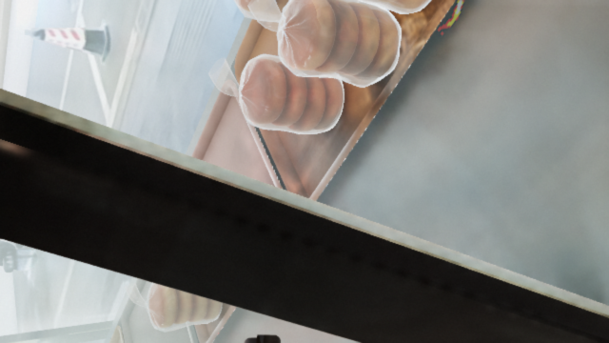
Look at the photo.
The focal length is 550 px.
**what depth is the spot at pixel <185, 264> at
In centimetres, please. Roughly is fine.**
Approx. 13 centimetres

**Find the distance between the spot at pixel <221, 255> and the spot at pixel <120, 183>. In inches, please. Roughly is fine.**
Approx. 1 inch

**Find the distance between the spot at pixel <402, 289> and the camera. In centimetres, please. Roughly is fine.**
Approx. 14 centimetres

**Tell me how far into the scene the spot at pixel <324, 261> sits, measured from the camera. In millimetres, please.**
Approx. 129 millimetres

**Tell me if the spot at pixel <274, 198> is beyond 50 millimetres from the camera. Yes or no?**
Yes

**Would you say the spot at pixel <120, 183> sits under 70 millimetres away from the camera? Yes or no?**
No

